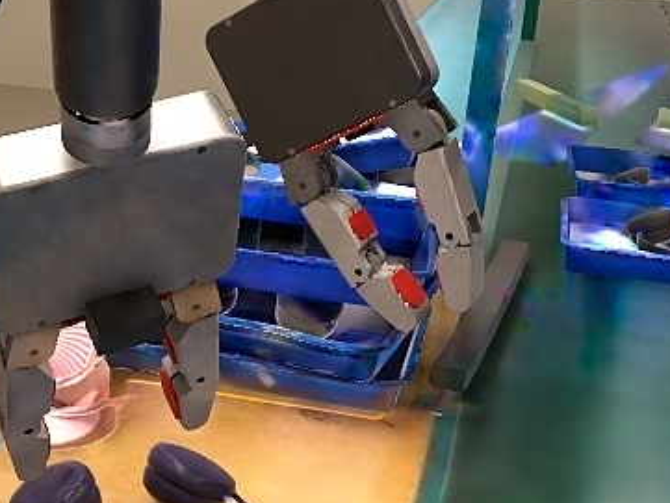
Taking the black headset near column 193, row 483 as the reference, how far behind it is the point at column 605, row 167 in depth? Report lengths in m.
Close to 1.17 m.
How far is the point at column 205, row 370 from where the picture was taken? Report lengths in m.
Roughly 0.80 m from the viewpoint.
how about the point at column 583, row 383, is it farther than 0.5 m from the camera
yes
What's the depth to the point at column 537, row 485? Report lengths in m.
It's about 1.03 m away.
